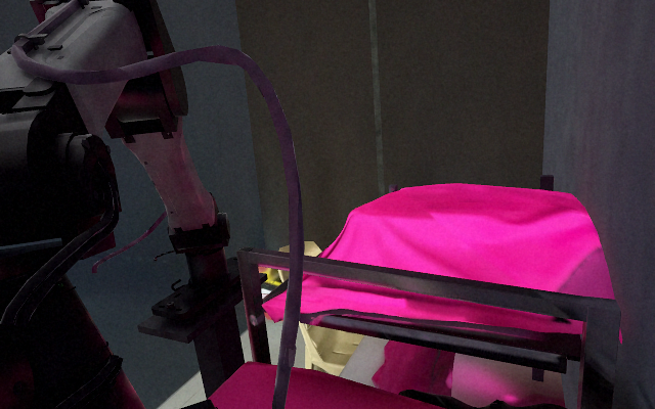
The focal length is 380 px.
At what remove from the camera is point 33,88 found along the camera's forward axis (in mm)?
173

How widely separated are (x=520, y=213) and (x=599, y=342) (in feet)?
0.661

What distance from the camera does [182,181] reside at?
0.477 meters

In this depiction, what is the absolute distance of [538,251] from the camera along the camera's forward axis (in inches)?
16.59

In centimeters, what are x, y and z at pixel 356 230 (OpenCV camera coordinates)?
(3.9, 3.5, 51.1)

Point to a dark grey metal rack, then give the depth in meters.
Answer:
[457, 287], 0.353 meters

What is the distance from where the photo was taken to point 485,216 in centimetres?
47.7

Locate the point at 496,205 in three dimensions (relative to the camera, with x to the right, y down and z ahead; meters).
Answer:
(0.225, 0.001, 0.510)

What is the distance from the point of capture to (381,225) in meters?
0.500

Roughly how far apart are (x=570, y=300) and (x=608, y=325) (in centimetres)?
3.1

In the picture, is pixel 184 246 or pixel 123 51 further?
pixel 184 246

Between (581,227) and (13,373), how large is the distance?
527 mm

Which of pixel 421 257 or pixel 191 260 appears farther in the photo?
pixel 191 260

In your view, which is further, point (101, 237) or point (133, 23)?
point (133, 23)

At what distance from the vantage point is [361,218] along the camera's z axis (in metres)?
0.517

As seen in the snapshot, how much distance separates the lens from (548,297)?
12.81 inches

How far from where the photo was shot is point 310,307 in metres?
0.447

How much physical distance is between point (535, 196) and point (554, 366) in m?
0.290
